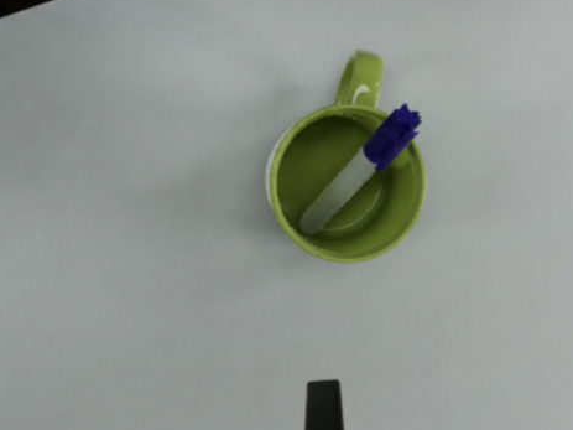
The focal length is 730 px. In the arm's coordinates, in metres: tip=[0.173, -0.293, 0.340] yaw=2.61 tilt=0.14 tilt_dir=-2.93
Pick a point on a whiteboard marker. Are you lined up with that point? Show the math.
Whiteboard marker: at (317, 216)
Going straight down, the gripper lands at: (314, 243)
Offset right in the picture ≈ -0.001 m
Offset up in the picture ≈ 0.021 m
Picture right, in the arm's axes = (cos(yaw), sin(yaw)) = (cos(2.61), sin(2.61)) = (-0.862, 0.507)
Picture up, in the arm's axes = (-sin(yaw), cos(yaw)) = (-0.507, -0.862)
Move = offset right × picture right + offset up × picture up = -0.001 × (-0.862, 0.507) + 0.021 × (-0.507, -0.862) = (-0.010, -0.019) m
Goal = tip + move = (0.173, -0.293) + (-0.010, -0.019) = (0.163, -0.312) m
Distance to move = √((-0.010)² + (-0.019)²) = 0.021 m
Lined up (within 0.02 m)? 0.021 ≥ 0.02, so no
